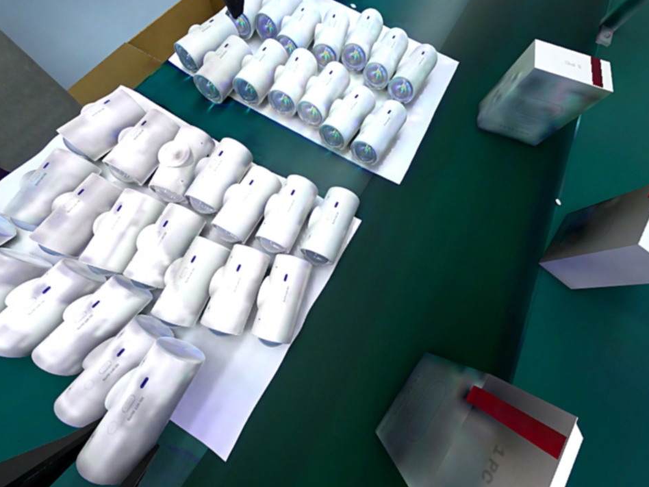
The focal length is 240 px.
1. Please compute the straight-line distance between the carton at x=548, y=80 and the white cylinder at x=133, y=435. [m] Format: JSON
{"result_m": 0.614}
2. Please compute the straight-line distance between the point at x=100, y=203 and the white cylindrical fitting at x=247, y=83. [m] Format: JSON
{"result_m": 0.254}
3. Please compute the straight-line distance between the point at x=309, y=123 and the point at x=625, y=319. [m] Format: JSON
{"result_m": 0.562}
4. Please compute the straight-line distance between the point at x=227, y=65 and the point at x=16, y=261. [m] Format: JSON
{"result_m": 0.357}
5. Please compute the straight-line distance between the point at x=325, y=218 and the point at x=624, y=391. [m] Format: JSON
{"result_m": 0.466}
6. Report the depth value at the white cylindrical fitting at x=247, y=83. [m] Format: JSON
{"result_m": 0.353}
